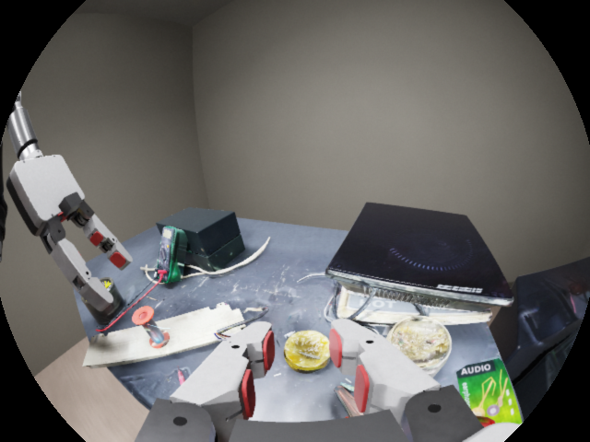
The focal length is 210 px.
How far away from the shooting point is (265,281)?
478 mm

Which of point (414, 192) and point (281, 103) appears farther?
point (281, 103)

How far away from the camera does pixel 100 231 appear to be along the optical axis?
10.56 inches

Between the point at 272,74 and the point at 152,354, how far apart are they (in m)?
1.809

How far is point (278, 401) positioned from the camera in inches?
8.41

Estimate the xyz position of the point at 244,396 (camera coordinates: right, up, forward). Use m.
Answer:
(-0.027, -0.093, 0.082)

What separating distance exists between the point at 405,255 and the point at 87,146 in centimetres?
203.2

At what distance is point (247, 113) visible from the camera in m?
1.632

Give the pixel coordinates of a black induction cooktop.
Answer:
(455, 263)

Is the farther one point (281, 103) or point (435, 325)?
point (281, 103)

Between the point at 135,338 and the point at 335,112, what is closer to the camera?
the point at 135,338

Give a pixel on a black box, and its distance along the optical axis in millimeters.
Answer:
[209,238], 484 millimeters

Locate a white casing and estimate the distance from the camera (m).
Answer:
[190, 331], 0.310 m

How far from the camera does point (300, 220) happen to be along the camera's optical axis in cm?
180.3

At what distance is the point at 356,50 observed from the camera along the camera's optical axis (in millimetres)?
1054

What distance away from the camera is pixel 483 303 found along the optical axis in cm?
19.2

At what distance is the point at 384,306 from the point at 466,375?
19.5 centimetres

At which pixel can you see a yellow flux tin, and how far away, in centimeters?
(305, 339), 29.7 centimeters

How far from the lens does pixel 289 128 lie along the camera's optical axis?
1.520 metres

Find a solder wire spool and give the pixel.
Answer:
(147, 323)

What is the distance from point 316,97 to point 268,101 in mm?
415

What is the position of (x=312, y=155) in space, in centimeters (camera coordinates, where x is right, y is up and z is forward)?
(12.9, 49.7, 152.7)
